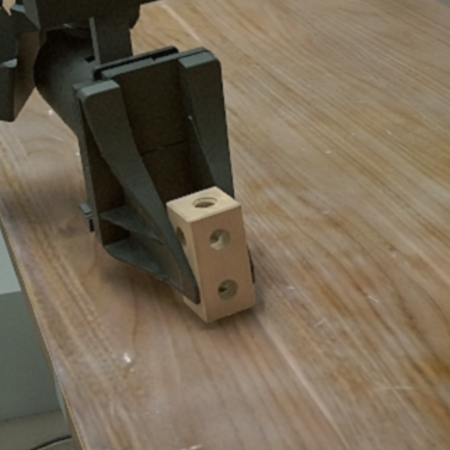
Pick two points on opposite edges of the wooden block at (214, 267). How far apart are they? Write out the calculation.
Actual size ≈ 6.7 cm
Edge pixels: (200, 190), (224, 316)
Apparent size = √((224 − 200)² + (316 − 190)²) = 128 px
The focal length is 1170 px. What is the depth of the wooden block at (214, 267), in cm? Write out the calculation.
Depth = focal length × actual size ÷ apparent size = 1170 × 6.7 ÷ 128 = 61.2 cm
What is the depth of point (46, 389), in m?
2.025
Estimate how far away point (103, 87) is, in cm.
60.2
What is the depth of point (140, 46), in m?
1.041
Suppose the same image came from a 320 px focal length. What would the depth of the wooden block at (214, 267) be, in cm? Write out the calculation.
Depth = focal length × actual size ÷ apparent size = 320 × 6.7 ÷ 128 = 16.8 cm
